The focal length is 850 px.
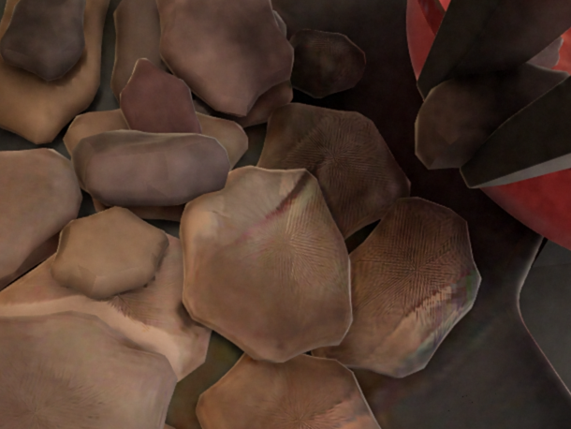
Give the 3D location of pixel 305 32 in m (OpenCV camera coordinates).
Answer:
(0.005, -0.048, 0.223)

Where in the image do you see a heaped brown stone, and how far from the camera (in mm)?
[24,196], 151 mm

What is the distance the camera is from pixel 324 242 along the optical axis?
0.169 m

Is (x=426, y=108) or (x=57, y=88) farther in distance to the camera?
(x=57, y=88)

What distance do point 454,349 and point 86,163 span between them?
92 mm

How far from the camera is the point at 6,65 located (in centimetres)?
18.6

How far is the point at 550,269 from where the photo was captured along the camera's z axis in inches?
10.42

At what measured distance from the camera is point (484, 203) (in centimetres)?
22.5

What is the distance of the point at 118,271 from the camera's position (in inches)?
5.99

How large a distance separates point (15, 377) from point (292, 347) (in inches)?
1.91

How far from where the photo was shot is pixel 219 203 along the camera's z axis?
16.2 centimetres

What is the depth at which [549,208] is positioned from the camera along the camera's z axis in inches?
7.78

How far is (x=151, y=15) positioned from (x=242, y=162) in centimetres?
4.4

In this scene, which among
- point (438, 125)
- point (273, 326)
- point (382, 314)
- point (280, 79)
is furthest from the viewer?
point (280, 79)

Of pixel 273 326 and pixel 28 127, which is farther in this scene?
pixel 28 127

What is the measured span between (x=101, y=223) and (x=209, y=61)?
0.051 metres

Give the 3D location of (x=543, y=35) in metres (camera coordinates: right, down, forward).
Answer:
(0.042, -0.029, 0.138)

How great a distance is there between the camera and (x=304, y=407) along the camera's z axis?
0.157 m
